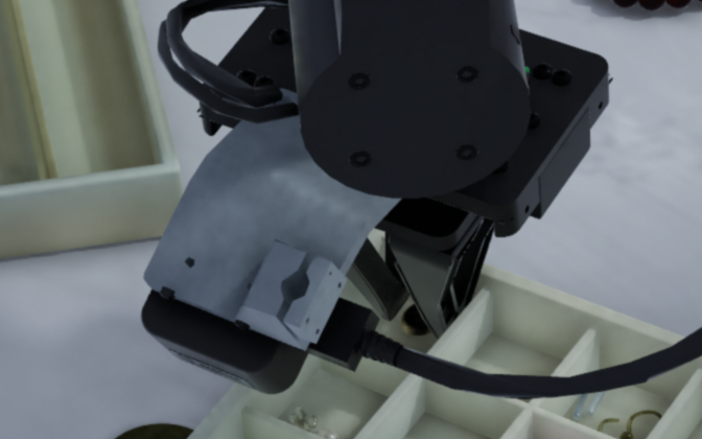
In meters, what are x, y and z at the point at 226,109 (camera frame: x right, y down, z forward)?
(-0.031, -0.027, 0.793)

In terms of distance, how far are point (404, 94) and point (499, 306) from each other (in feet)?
0.696

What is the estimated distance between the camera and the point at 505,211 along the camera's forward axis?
87.3 cm

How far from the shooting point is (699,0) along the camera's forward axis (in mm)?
1114

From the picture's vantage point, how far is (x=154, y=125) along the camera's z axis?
1.032 m

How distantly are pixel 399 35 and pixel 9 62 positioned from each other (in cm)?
35.7

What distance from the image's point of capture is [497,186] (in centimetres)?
87.5

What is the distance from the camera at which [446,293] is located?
95.2cm

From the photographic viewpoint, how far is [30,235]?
101.9cm

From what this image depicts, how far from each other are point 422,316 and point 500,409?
4.0 centimetres

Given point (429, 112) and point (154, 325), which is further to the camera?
point (154, 325)

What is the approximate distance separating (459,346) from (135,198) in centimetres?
12.2

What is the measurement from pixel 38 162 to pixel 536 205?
0.728ft

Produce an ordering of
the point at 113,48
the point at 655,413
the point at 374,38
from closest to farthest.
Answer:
the point at 374,38 → the point at 655,413 → the point at 113,48

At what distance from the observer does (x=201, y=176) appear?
34.58 inches

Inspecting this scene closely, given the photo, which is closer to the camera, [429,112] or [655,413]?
[429,112]

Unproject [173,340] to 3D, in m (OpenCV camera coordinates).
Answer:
(-0.048, 0.033, 0.871)

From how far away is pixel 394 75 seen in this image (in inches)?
30.34

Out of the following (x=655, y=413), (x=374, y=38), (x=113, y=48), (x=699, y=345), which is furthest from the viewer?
(x=113, y=48)

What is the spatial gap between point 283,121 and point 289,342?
6.8 cm

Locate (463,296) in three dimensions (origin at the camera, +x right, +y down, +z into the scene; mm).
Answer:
(34, 23, 969)

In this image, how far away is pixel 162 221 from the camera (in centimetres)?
102.5

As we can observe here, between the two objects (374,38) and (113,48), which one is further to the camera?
(113,48)
